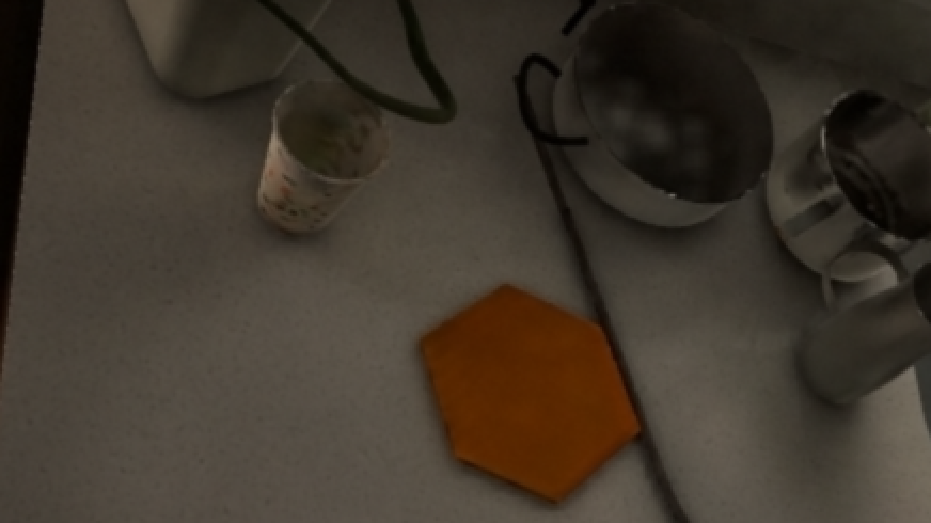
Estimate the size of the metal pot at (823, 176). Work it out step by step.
Physical size ≈ 19.3 cm
Edges: (796, 255), (928, 128)
Size in the image = √((928 - 796)² + (255 - 128)²) = 183 px
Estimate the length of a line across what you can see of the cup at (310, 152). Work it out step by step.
Physical size ≈ 7.9 cm
Edges: (273, 115), (352, 194)
Size in the image = √((352 - 273)² + (194 - 115)²) = 112 px
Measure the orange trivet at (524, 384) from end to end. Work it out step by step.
Physical size ≈ 18.6 cm
Edges: (489, 292), (567, 495)
Size in the image = √((567 - 489)² + (495 - 292)²) = 217 px
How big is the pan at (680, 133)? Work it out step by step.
Physical size ≈ 21.8 cm
Edges: (578, 39), (744, 195)
Size in the image = √((744 - 578)² + (195 - 39)²) = 228 px
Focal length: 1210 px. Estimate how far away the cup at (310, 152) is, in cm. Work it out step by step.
Distance from the camera = focal length × physical size / size in the image = 1210 × 7.9 / 112 = 85.3 cm
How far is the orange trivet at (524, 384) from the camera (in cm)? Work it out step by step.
Distance from the camera = focal length × physical size / size in the image = 1210 × 18.6 / 217 = 103.7 cm
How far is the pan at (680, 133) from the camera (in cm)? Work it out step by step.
Distance from the camera = focal length × physical size / size in the image = 1210 × 21.8 / 228 = 115.7 cm
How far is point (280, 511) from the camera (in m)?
0.886
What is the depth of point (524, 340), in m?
1.032
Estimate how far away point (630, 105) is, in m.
1.194
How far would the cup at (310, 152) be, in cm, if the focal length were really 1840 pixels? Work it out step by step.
Distance from the camera = focal length × physical size / size in the image = 1840 × 7.9 / 112 = 129.8 cm
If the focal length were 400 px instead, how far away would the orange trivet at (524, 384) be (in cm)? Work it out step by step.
Distance from the camera = focal length × physical size / size in the image = 400 × 18.6 / 217 = 34.3 cm
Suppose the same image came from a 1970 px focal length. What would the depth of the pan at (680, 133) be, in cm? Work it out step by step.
Distance from the camera = focal length × physical size / size in the image = 1970 × 21.8 / 228 = 188.4 cm
